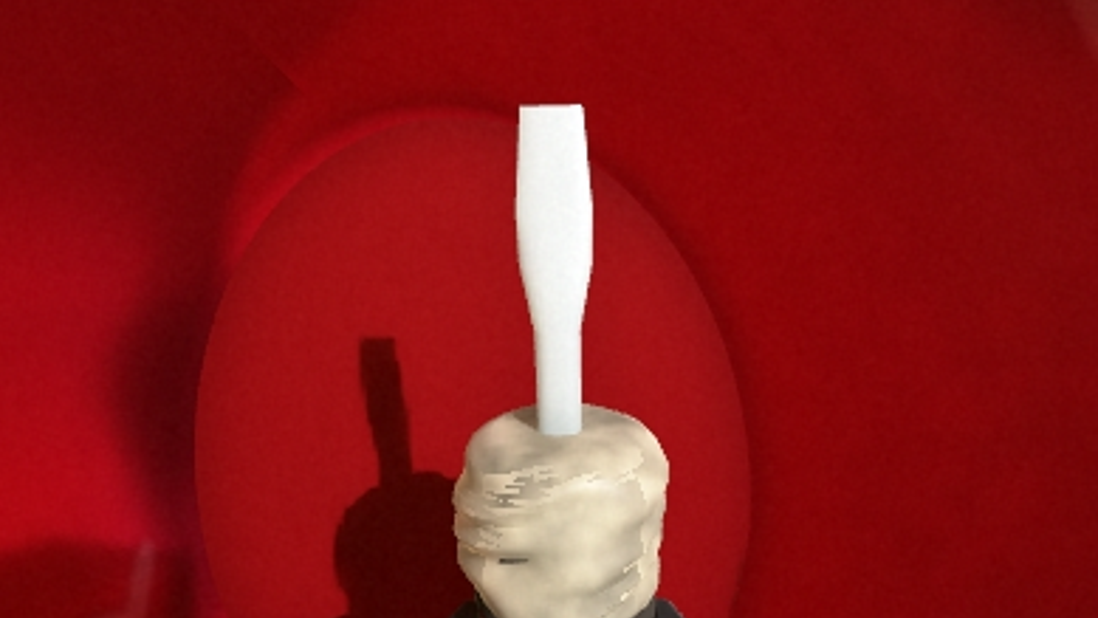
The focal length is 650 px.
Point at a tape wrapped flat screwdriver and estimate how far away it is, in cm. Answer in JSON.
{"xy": [526, 537], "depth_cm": 7.5}
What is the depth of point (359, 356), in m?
0.138
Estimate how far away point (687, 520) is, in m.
0.156
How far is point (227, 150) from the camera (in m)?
0.109
